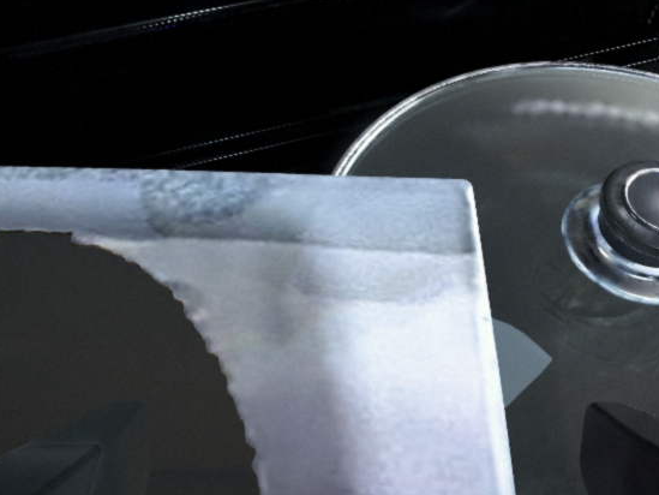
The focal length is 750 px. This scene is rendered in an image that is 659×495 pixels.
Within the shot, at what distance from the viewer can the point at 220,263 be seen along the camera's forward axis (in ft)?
0.299

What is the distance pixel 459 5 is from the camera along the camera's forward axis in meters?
0.442

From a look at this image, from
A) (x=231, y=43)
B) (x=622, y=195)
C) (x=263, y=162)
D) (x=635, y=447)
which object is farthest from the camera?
(x=263, y=162)

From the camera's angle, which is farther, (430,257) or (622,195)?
(622,195)

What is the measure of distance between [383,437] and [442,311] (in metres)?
0.017

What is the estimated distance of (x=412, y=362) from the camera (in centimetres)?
8.4

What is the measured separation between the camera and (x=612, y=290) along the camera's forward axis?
28.4 centimetres

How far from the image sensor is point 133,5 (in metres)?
0.388

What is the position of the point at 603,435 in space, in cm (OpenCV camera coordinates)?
(3.3, 2.3, 9.1)

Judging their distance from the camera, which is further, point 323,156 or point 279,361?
point 323,156

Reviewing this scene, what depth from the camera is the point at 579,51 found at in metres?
0.491

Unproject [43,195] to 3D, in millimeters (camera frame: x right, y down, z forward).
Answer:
(-37, -7, 97)

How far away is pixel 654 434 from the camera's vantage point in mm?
83

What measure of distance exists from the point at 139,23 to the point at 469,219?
0.330 meters

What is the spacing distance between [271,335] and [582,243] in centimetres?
23.5

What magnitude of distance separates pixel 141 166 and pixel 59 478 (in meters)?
0.379

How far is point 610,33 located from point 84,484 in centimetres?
50.6

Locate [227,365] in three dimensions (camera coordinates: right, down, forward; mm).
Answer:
(-11, 13, 83)

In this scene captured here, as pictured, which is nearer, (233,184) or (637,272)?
(233,184)

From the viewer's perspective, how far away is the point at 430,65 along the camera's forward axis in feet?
1.552

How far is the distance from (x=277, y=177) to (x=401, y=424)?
3.7 cm

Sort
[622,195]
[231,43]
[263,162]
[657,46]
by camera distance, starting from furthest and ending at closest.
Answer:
[657,46] > [263,162] > [231,43] > [622,195]

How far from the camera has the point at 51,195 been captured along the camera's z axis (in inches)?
3.81
